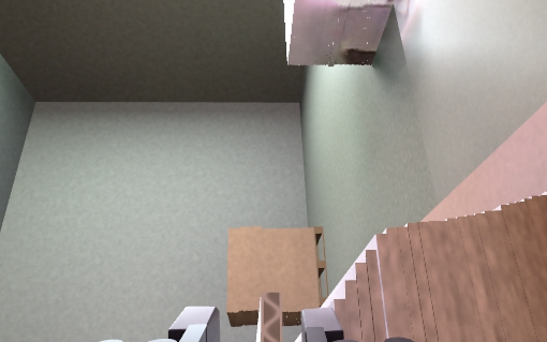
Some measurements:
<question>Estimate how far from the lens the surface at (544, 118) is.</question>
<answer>About 33.0 cm.</answer>
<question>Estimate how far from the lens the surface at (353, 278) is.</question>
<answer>About 17.8 cm.</answer>
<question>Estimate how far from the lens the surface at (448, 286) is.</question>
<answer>About 17.8 cm.</answer>
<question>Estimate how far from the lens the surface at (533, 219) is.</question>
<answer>About 20.4 cm.</answer>
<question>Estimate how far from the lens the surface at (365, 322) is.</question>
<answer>About 16.7 cm.</answer>
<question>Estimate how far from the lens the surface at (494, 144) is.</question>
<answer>About 179.3 cm.</answer>
